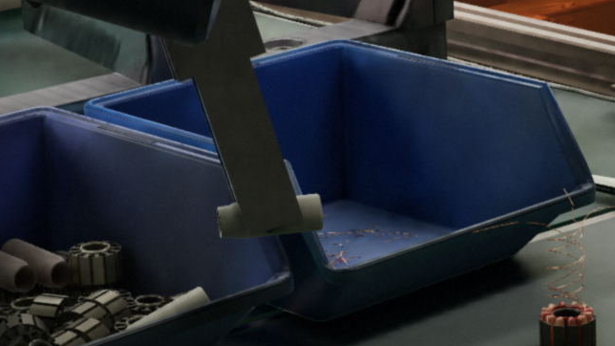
### Which lies at the greater depth: the spot at (163,98) or the wound copper coil at (556,336)? Reply in plain English.
The spot at (163,98), it's more distant.

### How far are the spot at (418,146) and the spot at (163,98) from each other? Reply in plain English.
Somewhere around 96 mm.

### How far is the spot at (418,146) from where the picture was taken? Reply in plain English.
About 826 mm.

### By what amount is the spot at (594,71) deeper than the spot at (405,207)? Reply in plain English.
Looks like 169 mm.

### Where along the depth axis is the spot at (29,311), counting from the camera? Reply in plain English.
Somewhere near 718 mm.

